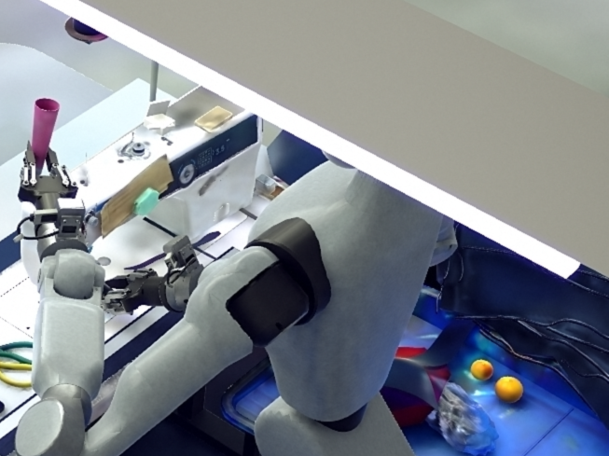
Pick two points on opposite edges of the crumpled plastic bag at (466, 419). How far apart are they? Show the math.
Actual span ~ 9.2 cm
Edge pixels: (447, 442), (480, 404)
Apparent span = sqrt((480 - 447)**2 + (442 - 404)**2) = 50 px
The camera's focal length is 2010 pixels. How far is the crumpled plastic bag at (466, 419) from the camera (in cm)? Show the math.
Depth = focal length * actual span / apparent span = 2010 * 9.2 / 50 = 369.8 cm
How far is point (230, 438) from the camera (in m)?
4.138
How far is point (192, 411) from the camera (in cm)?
415.7
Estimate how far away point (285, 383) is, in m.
2.957
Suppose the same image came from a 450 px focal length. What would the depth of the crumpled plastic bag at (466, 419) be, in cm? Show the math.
Depth = focal length * actual span / apparent span = 450 * 9.2 / 50 = 82.8 cm
